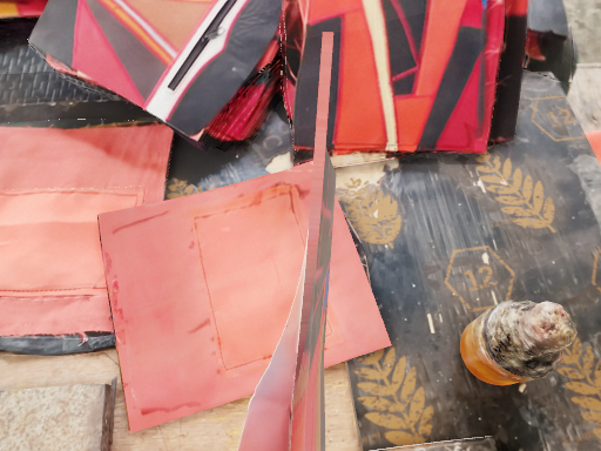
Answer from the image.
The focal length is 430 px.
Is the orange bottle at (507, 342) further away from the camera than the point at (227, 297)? no
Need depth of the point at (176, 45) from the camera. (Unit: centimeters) 47.9 cm
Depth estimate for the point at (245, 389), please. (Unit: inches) 15.5 in
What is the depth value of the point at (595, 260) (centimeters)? 45.6 cm
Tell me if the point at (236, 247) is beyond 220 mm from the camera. yes
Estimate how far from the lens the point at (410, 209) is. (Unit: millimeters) 475 mm
